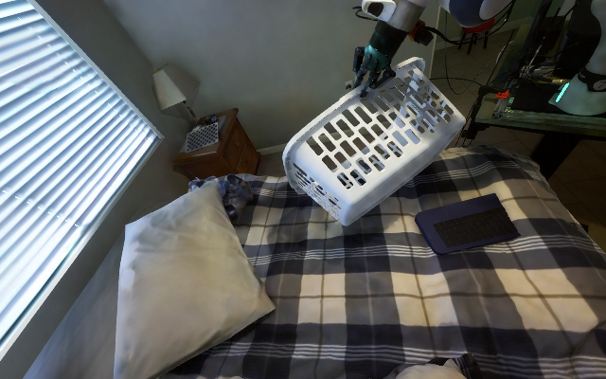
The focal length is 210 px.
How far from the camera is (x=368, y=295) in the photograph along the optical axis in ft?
2.27

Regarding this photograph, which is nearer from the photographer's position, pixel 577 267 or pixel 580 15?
pixel 577 267

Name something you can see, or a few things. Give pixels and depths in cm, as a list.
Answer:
- lamp (165, 85): 165.9 cm
- nightstand drawer (237, 141): 197.0 cm
- cream pillow (166, 257): 78.8 cm
- plaid fabric (472, 371): 48.2 cm
- white perforated panel (202, 135): 179.3 cm
- white laundry basket (389, 177): 58.7 cm

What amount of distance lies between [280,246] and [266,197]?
29.4cm

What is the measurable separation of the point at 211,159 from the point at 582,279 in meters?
1.96

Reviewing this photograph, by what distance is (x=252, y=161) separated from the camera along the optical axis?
2259mm

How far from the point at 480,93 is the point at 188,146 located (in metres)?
1.96

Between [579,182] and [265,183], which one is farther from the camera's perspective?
[579,182]

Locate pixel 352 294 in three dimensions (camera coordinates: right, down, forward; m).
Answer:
(0.165, 0.347, 0.711)

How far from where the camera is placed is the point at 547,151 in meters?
0.94

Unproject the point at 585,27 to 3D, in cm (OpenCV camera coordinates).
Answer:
(114.8, -65.9, 87.1)

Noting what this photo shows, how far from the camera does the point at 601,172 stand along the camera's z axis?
53.59 inches

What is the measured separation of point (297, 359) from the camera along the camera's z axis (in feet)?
2.05

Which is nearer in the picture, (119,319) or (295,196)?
(119,319)

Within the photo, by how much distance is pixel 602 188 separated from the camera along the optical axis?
1.31 meters

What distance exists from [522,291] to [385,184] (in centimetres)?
46.0

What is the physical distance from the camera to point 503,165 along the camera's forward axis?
2.698 ft

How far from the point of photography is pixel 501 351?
53.2 centimetres
